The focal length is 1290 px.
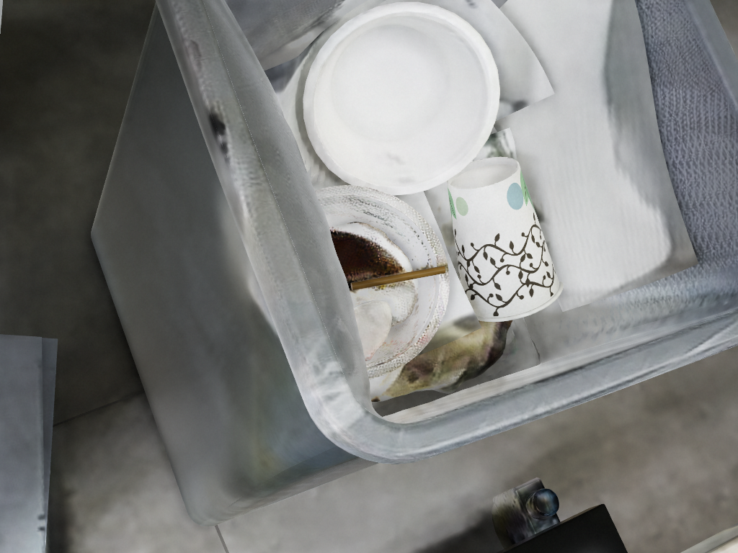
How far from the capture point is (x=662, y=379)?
148.8 cm

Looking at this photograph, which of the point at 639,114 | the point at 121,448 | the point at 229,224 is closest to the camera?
the point at 229,224

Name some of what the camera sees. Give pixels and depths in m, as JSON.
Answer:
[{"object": "paper cup", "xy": [491, 235], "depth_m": 1.021}, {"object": "paper bowl", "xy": [403, 122], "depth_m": 1.066}]

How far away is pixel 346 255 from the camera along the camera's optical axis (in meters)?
1.022

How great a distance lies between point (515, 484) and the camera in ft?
4.543

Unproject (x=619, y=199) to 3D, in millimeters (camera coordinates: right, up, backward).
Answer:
(197, 60, -1018)

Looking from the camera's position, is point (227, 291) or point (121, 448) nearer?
point (227, 291)

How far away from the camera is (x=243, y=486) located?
1.056 m

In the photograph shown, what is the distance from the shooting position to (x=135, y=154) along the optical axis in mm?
1050

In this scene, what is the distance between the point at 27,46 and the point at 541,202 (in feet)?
1.955

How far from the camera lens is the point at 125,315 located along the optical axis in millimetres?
1262

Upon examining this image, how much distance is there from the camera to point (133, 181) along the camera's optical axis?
1.082 metres

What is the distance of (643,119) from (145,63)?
0.377 m

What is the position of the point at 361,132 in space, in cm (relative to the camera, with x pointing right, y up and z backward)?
(-0.6, 11.8, -106.0)

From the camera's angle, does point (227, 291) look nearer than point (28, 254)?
Yes

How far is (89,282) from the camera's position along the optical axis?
1297 mm

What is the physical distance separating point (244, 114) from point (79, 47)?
0.633m

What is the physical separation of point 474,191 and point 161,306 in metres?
0.297
